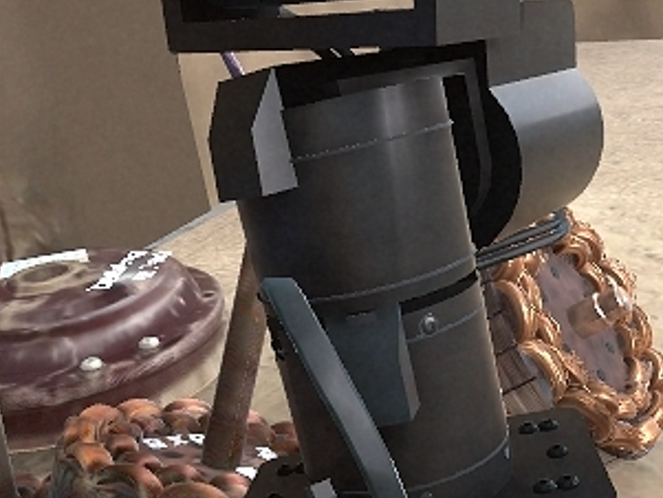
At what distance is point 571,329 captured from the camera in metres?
0.45

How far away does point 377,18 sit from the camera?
17.3cm

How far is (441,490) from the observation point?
0.640ft

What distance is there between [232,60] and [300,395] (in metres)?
0.19

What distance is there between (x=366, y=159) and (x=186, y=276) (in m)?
0.47

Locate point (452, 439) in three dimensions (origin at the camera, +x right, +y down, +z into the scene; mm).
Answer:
(30, 46, 195)

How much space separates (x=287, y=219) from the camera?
0.620 feet

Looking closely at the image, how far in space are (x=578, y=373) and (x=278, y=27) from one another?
28.3 centimetres

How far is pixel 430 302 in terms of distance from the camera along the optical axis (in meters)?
0.19

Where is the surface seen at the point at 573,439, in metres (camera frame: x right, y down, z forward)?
(0.068, 0.054, 0.224)

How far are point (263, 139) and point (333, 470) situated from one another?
82 millimetres

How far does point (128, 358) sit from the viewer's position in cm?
54.6

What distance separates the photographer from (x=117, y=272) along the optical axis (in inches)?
24.33

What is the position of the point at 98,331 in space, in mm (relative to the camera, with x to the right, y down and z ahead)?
(-154, 56, 549)

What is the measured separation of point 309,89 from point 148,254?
0.51 meters

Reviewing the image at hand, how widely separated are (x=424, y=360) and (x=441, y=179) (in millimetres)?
43

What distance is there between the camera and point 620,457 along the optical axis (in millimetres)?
418

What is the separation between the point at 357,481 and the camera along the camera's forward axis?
0.20m
